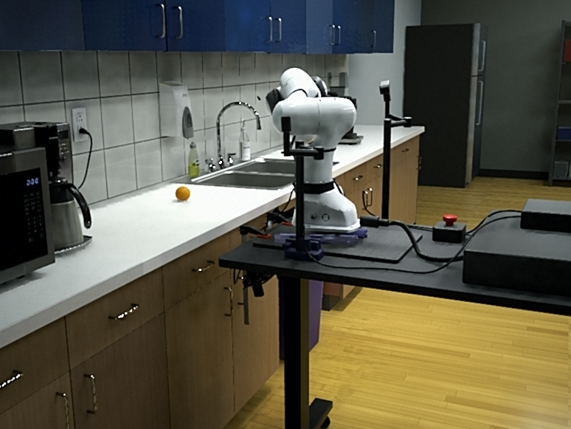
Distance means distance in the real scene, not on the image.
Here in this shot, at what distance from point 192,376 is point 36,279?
0.714 m

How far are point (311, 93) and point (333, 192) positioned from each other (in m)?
0.320

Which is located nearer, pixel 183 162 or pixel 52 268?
pixel 52 268

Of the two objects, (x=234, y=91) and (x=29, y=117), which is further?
(x=234, y=91)

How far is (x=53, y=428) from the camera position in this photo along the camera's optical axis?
153.7 centimetres

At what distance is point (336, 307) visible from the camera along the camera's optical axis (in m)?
3.800

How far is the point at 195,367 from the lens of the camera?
216.6 centimetres

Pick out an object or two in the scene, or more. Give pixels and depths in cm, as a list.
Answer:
- socket [76, 122]: 237.9 cm

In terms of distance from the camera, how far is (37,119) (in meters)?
2.208

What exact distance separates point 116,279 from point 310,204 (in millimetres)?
630

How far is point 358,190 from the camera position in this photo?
380.4cm

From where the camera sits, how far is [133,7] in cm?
205.6

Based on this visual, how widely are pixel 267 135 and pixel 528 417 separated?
215.2cm

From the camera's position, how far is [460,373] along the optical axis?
9.848 ft

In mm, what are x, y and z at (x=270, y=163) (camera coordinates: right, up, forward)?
(-84, 280, 3585)

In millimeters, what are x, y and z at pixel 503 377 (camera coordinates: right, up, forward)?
(974, -730, 2969)

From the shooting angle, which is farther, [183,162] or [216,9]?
[183,162]

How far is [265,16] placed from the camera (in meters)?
2.972
